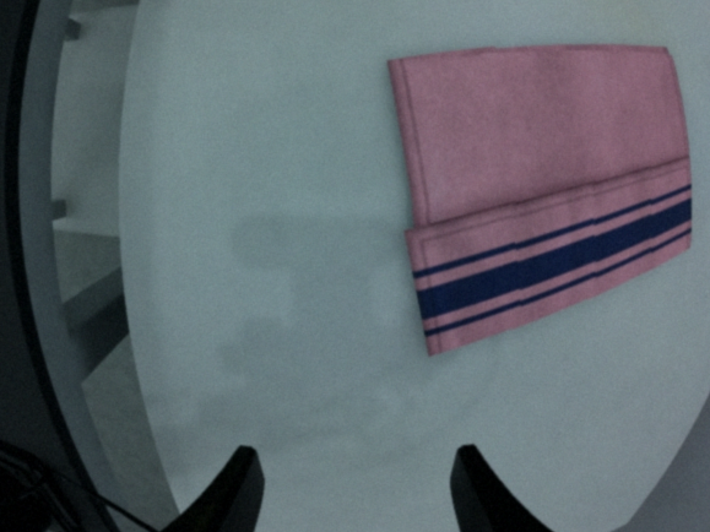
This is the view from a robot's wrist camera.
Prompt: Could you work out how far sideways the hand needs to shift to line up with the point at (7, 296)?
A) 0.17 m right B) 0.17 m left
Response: B

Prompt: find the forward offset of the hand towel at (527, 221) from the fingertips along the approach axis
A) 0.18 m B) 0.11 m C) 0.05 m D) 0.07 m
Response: B

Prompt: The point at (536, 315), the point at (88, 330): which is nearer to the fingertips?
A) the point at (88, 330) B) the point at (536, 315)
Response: B

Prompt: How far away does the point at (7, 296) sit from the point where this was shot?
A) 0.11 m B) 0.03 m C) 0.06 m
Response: A

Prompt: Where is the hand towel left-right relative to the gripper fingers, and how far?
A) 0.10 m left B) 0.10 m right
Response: B

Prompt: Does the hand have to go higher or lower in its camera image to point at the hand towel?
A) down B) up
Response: B

